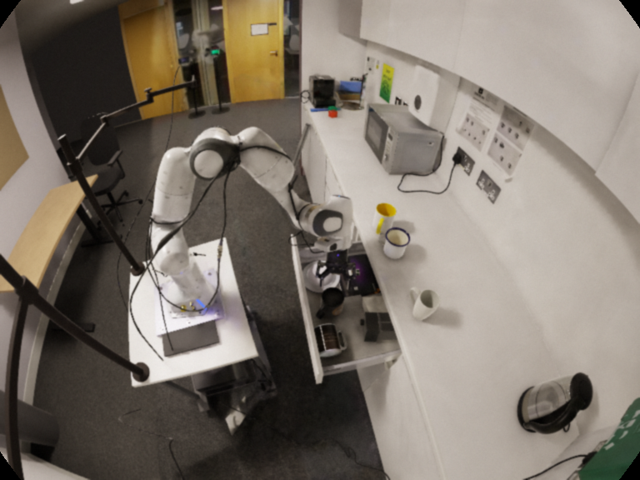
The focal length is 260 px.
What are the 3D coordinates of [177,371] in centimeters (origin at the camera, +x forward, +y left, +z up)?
(77.2, 50.9, -47.0)

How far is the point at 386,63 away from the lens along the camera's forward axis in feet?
5.454

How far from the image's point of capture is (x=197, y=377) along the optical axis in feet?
4.153

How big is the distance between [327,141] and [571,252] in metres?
1.431

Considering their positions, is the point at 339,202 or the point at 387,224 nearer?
the point at 339,202

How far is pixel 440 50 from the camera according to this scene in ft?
2.347

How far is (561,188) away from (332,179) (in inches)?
45.07

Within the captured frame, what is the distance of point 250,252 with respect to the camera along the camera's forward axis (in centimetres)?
211.5

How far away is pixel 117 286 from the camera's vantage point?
180.3 cm

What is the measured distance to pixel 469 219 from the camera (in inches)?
44.90

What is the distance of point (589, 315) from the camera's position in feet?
1.672

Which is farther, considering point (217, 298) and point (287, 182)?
point (217, 298)

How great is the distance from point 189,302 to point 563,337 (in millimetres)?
1383

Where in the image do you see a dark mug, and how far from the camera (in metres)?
(332,347), 0.844 metres

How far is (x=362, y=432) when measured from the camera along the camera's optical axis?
4.054 ft

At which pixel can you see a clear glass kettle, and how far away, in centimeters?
(563, 397), 40.0 centimeters

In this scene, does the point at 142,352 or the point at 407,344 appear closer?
the point at 407,344

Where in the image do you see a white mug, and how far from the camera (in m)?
[423, 302], 0.804 m

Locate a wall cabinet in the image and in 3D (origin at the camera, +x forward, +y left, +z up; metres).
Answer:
(377,26), at (1.113, -0.318, 1.192)

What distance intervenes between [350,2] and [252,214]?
2011mm

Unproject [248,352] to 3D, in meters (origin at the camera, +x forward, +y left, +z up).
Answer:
(0.851, 0.251, -0.395)
